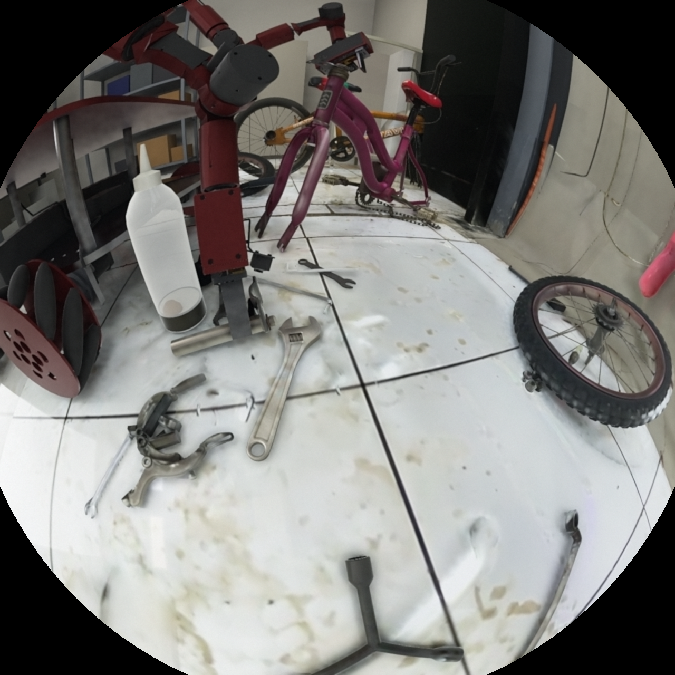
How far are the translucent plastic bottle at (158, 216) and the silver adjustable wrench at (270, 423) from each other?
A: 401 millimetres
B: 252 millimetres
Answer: B: 252 millimetres
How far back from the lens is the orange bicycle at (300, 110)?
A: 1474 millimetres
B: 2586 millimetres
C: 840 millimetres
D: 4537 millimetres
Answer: C: 840 millimetres
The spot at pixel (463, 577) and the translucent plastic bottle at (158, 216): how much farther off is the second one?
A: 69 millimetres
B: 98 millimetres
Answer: A: 69 millimetres
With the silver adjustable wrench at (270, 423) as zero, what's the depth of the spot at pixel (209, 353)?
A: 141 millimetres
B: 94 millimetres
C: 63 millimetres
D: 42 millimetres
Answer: C: 63 millimetres
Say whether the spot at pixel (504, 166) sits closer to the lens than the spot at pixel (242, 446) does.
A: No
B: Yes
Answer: A: No
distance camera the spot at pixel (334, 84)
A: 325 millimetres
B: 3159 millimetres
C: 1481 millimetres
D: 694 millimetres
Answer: A: 325 millimetres
